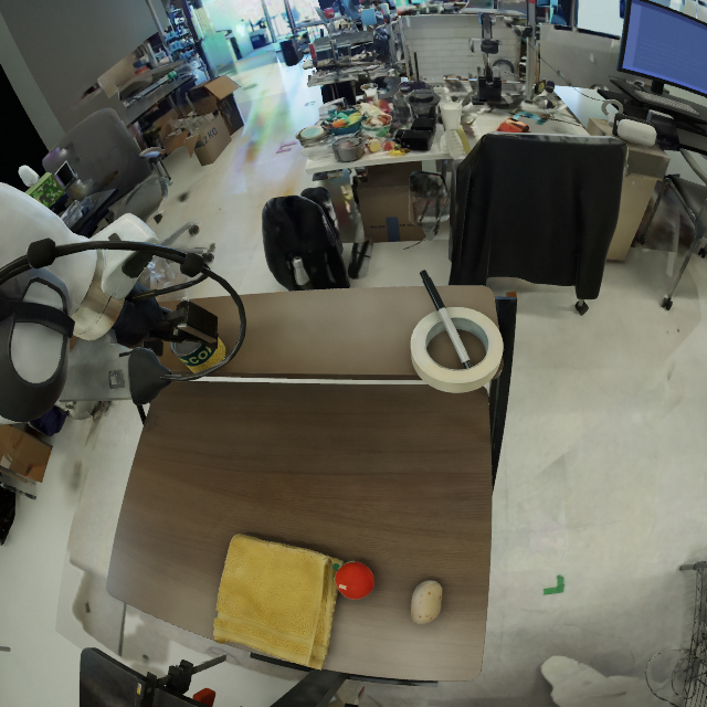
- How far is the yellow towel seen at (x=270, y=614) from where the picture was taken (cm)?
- about 40.7 cm
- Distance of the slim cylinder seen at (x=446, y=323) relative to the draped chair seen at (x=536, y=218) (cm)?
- about 80.3 cm
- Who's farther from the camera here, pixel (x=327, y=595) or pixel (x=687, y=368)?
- pixel (x=687, y=368)
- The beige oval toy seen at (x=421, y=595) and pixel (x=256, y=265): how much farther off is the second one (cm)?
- about 150.4 cm
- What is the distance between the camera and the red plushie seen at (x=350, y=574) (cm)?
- about 40.2 cm
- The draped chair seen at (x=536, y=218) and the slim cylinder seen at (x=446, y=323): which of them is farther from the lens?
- the draped chair
